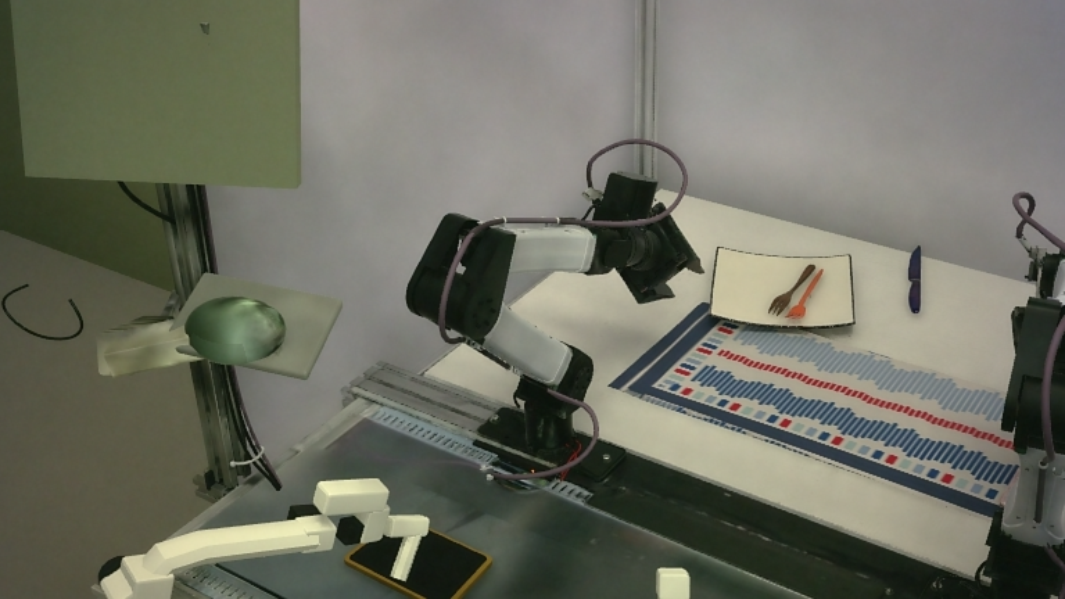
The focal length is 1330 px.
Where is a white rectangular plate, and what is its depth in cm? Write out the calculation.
Location: (767, 278)
Edge pixels: (711, 285), (853, 293)
Apparent span = √((853 − 711)² + (293 − 285)²) = 142 px
Physical span ≈ 21.7 cm
Depth = focal length × physical span / apparent span = 1330 × 21.7 / 142 = 203.2 cm
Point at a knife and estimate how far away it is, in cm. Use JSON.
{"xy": [914, 307], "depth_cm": 202.2}
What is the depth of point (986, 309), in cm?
202.7
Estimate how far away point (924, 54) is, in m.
2.083
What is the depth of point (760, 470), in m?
1.703
